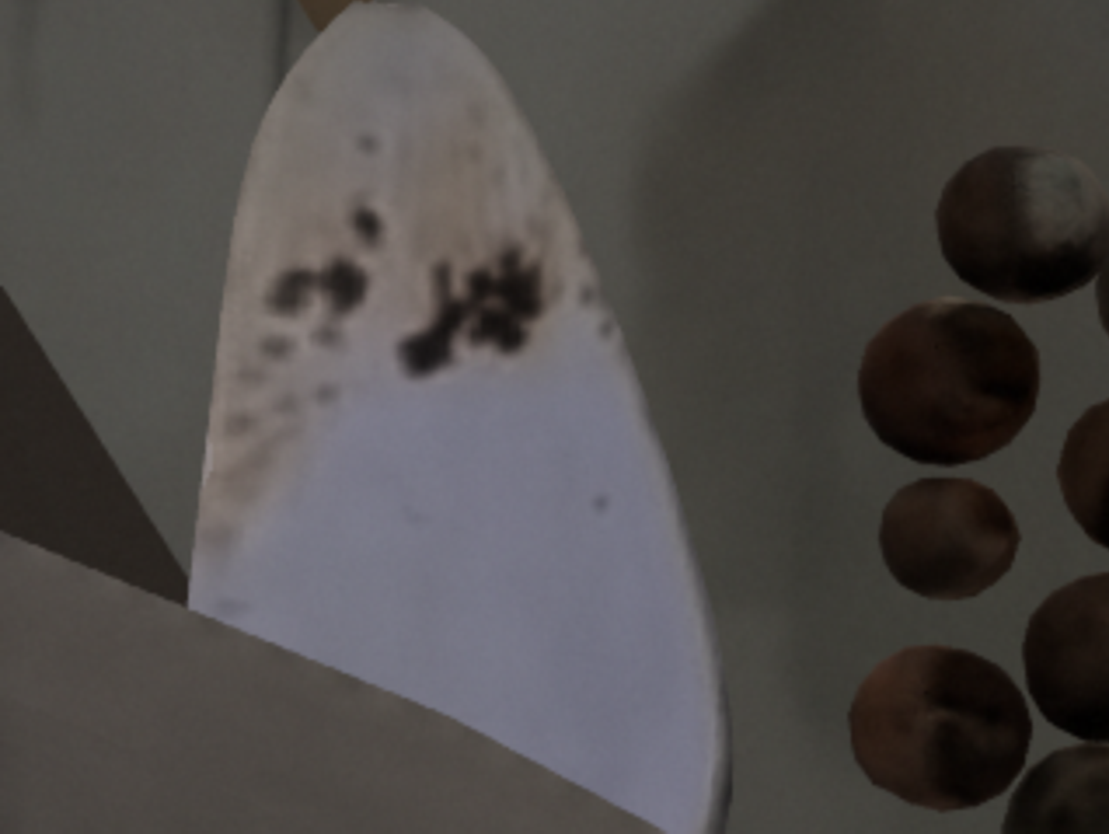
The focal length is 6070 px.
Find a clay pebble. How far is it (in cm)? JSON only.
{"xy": [922, 361], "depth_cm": 76.9}
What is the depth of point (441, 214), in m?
0.81
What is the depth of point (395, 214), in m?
0.81
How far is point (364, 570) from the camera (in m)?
0.79
